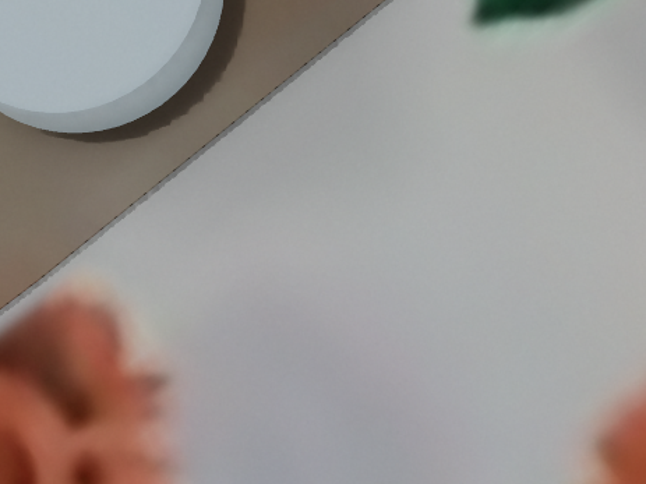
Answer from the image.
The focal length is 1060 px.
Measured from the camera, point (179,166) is 20.2 cm away.
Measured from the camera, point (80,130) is 20.1 cm away.
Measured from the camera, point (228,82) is 20.2 cm away.
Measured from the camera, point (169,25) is 19.2 cm away.
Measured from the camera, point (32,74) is 19.3 cm away.
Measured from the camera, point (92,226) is 20.1 cm away.
